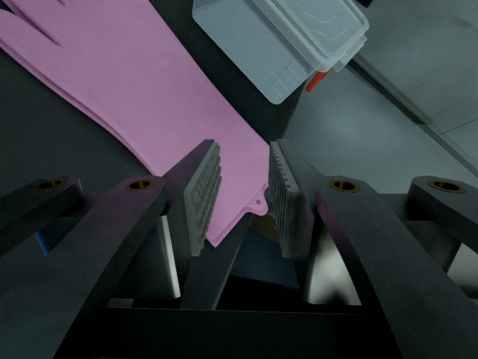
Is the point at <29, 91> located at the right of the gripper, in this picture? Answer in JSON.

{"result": false}

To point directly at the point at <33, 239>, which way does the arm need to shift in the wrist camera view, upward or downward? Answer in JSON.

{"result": "down"}

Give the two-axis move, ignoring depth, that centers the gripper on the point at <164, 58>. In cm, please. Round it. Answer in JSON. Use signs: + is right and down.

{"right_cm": -9, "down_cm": -6}

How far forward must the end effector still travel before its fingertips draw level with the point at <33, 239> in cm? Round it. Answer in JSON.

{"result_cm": 2}

